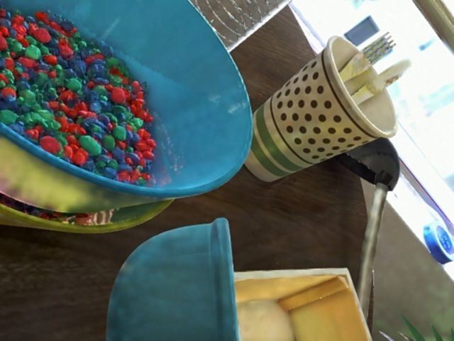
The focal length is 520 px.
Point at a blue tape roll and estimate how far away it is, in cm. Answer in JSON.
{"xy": [433, 236], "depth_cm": 114.8}
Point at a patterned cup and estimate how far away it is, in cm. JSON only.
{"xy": [310, 123], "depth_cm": 39.5}
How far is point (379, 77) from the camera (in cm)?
43.5
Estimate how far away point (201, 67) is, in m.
0.305
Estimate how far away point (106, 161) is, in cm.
26.0
